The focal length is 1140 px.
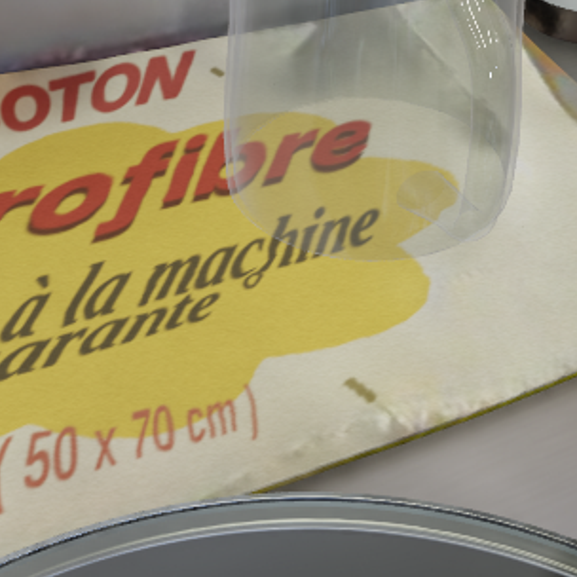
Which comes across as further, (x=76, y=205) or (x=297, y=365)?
(x=76, y=205)

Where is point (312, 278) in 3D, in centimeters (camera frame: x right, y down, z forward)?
(1.0, -0.4, 46.4)

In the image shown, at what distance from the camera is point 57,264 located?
47.3 centimetres

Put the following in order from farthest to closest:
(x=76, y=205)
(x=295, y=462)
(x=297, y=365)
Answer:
(x=76, y=205)
(x=297, y=365)
(x=295, y=462)

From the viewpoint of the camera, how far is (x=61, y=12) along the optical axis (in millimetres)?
554

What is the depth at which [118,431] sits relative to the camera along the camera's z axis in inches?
15.80

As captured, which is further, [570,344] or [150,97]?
[150,97]

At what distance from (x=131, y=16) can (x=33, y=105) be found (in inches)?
2.72

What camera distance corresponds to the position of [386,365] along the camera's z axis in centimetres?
42.6

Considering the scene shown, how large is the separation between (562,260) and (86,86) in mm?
244

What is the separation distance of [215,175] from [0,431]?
6.59 inches

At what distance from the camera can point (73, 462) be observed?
0.39m

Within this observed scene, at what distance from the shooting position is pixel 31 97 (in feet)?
1.80

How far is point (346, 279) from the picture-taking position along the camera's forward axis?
46.3cm

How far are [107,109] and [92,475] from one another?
0.22m

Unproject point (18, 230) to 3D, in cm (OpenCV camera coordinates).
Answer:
(-11.5, -2.4, 49.0)

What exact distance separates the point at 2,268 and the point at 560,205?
24.0cm

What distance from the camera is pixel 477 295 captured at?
1.493 feet

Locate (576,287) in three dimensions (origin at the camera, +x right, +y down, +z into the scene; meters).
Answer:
(0.116, 0.000, 0.458)

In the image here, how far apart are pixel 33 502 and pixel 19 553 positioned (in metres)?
0.16

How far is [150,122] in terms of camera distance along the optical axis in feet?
1.80

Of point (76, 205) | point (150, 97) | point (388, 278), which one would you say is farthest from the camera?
point (150, 97)

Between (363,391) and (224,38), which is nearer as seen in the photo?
(363,391)
